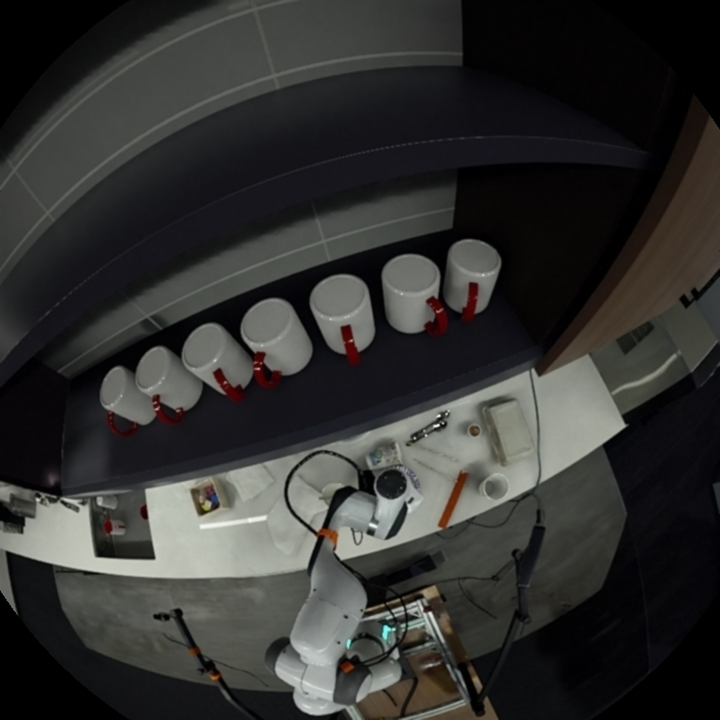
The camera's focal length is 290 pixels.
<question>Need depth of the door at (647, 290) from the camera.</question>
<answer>10.7 in</answer>
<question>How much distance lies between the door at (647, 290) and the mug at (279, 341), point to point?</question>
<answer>21.1 in</answer>
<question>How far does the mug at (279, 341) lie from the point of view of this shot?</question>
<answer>14.7 in</answer>
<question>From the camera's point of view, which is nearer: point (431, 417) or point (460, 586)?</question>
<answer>Point (431, 417)</answer>
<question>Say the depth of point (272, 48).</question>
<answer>7.8 in</answer>
